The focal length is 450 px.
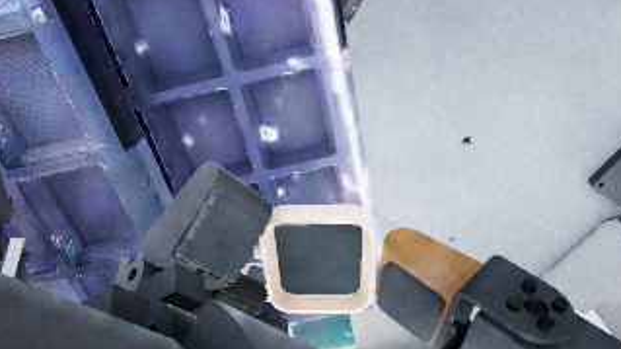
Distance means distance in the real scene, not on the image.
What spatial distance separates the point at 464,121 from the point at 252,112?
1.117ft

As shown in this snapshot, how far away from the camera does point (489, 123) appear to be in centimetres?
57.5

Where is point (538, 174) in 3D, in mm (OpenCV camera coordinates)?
(309, 1, 613)

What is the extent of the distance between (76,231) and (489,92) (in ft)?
1.556

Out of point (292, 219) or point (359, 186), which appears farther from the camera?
point (359, 186)

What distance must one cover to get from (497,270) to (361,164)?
0.744 ft

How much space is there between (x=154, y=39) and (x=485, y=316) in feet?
0.920

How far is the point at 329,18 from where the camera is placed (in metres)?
0.295

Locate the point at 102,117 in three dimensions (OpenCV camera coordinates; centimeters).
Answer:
(-11.5, -3.1, 24.9)

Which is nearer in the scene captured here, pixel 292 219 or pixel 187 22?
pixel 292 219

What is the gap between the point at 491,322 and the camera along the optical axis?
0.381ft

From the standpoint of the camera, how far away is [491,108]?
565mm

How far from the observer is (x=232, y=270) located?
0.125m

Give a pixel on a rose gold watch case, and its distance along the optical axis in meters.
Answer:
(341, 240), 0.147 meters

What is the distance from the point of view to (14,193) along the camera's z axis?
27.0cm

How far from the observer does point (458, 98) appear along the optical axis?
0.558 metres

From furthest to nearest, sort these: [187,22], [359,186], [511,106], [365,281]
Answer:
[511,106], [359,186], [187,22], [365,281]

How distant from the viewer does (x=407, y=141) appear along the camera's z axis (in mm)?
586
